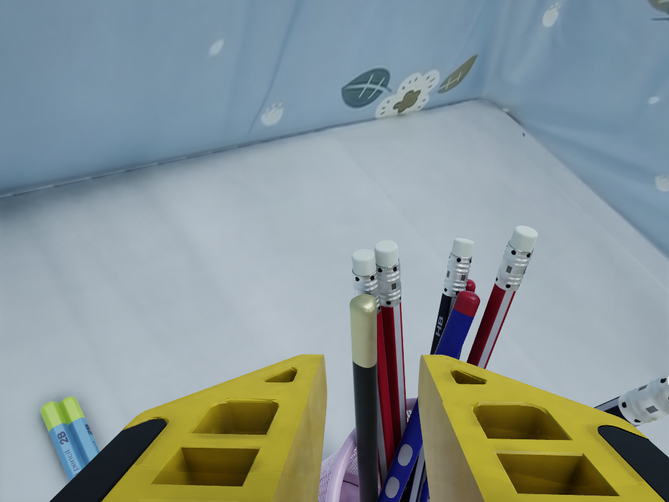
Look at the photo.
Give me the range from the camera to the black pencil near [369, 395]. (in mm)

134 mm

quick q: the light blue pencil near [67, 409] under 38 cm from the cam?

Yes

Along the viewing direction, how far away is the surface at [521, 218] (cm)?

47.9 cm

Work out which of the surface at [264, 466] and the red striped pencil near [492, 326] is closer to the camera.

The surface at [264, 466]

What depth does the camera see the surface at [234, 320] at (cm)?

27.3 cm

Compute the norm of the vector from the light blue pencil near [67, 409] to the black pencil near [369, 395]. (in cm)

15.0 cm

